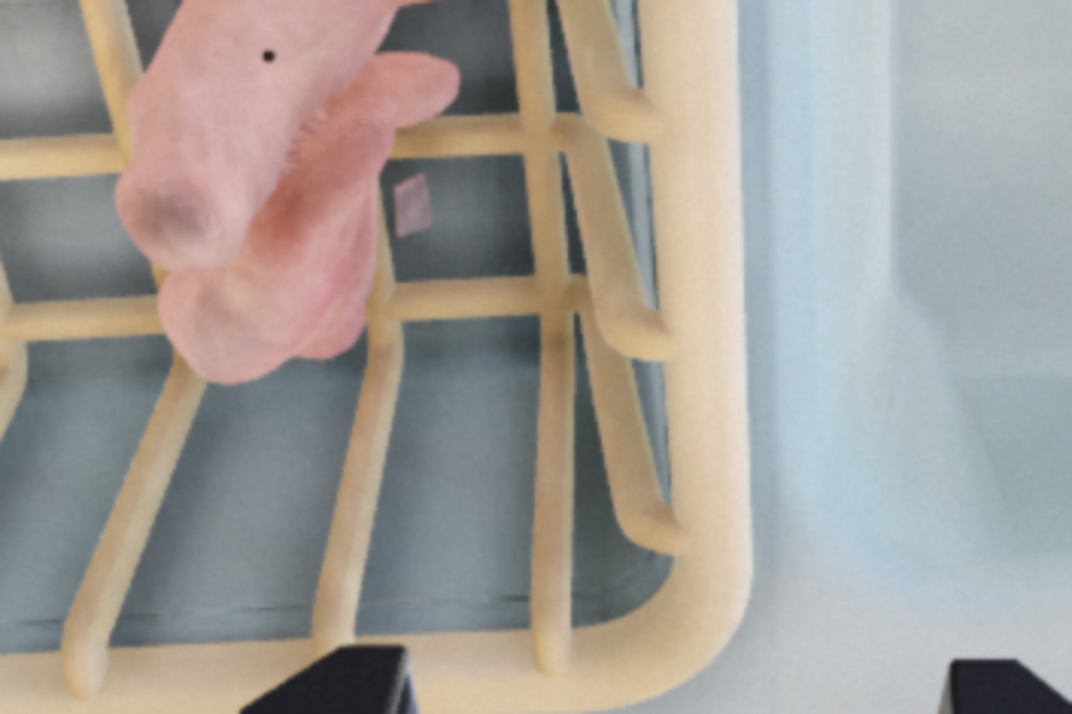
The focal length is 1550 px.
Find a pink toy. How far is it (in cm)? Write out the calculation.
Location: (280, 229)
Edges: (143, 74), (380, 169)
Apparent size = sqrt((380 - 143)^2 + (169 - 74)^2) = 255 px
True size ≈ 3.0 cm
Distance = focal length * true size / apparent size = 1550 * 3.0 / 255 = 18.2 cm
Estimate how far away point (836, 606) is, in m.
0.19
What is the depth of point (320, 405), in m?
0.23
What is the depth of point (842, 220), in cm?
18.4
